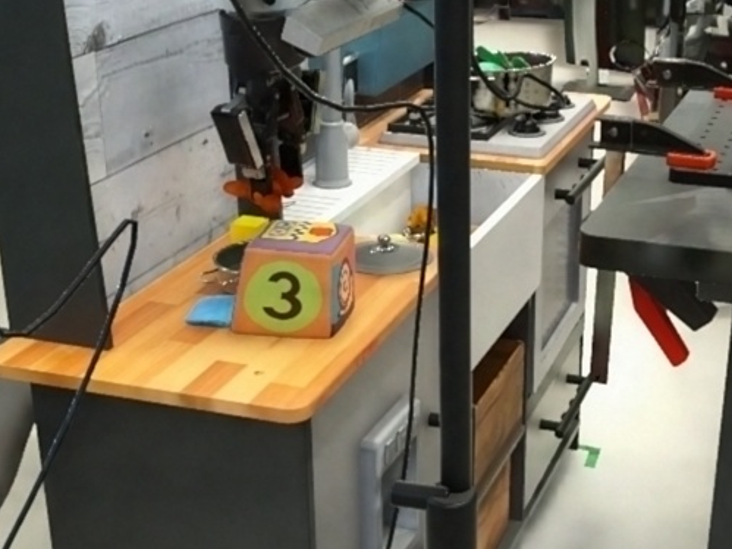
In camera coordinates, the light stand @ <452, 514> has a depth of 0.8 m.
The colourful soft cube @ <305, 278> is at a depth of 1.1 m.
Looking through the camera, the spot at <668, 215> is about 1.1 m away.
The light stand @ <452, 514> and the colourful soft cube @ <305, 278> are 0.4 m apart.
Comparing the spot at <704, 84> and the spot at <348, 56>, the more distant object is the spot at <348, 56>.
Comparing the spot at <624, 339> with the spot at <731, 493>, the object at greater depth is the spot at <624, 339>.
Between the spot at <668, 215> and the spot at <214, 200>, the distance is 0.5 m.
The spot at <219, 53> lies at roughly 1.4 m from the camera.
